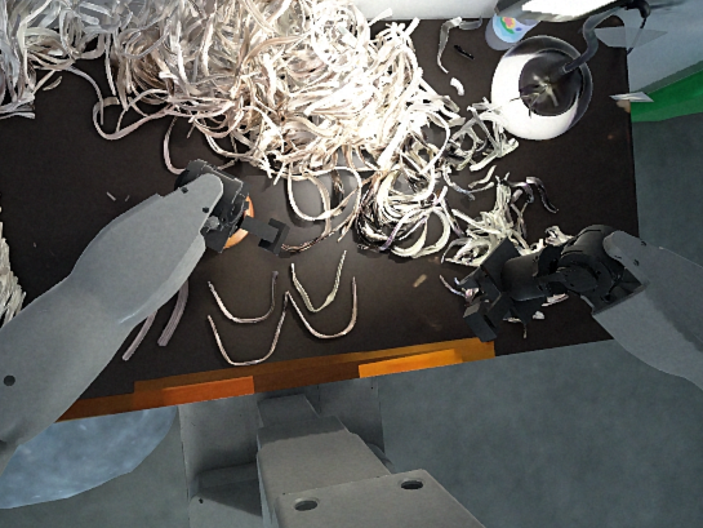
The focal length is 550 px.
Prompt: What is the depth value of the spot at pixel column 311, row 174?
Options: 86.4 cm | 43.4 cm | 61.3 cm
Response: 86.4 cm

Prompt: Would you say the spot at pixel column 502, row 123 lies more than 40 cm from where the camera is?
Options: No | Yes
Response: Yes

Prompt: Estimate the extra distance from the camera to the spot at pixel column 573, row 65 compared with the spot at pixel column 332, row 527.
Options: 17.3 cm | 25.1 cm | 36.3 cm
Response: 36.3 cm

Prompt: does the spot at pixel column 267, row 413 exceed 63 cm in distance from the camera
Options: Yes | No
Response: Yes

Prompt: How far is the spot at pixel column 668, row 103 from me, looking through this camera?
Options: 160.9 cm | 91.2 cm | 500.3 cm | 283.7 cm
Response: 160.9 cm

